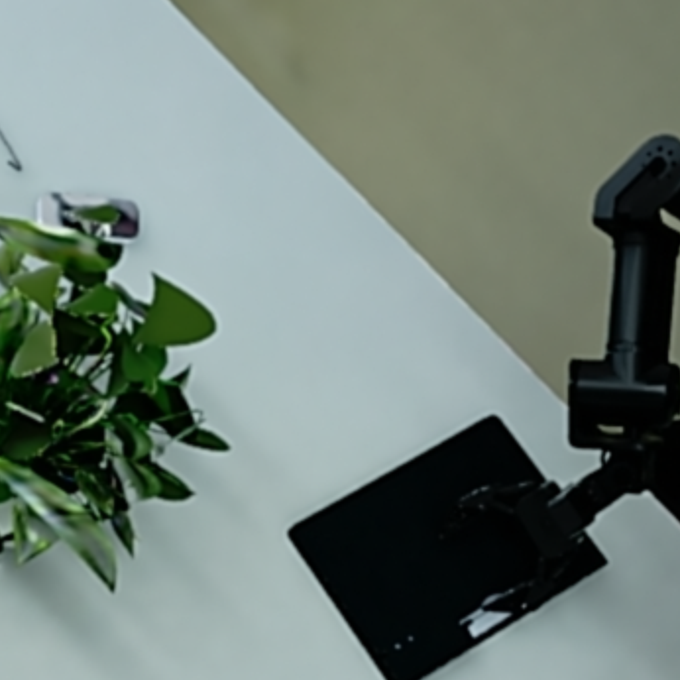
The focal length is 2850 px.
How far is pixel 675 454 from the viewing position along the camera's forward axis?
13.497 ft

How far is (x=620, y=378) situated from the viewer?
326.2 centimetres

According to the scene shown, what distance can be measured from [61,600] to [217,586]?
0.186 meters

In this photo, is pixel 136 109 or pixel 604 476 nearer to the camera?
pixel 604 476

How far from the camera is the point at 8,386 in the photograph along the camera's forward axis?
10.109ft

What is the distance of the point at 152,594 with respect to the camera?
3282 mm

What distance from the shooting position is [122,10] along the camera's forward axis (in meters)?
3.627

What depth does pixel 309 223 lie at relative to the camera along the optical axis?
3.571m

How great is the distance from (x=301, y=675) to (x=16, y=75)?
835 mm

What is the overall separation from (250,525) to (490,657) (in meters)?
0.326

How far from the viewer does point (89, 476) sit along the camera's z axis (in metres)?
3.103

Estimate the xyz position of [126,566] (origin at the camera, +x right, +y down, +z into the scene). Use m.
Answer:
(-0.246, 0.262, 3.288)

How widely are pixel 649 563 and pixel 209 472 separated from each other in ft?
1.850

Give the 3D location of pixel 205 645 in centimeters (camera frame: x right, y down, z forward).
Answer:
(-15.5, 35.1, 327.4)

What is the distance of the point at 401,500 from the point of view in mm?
3413
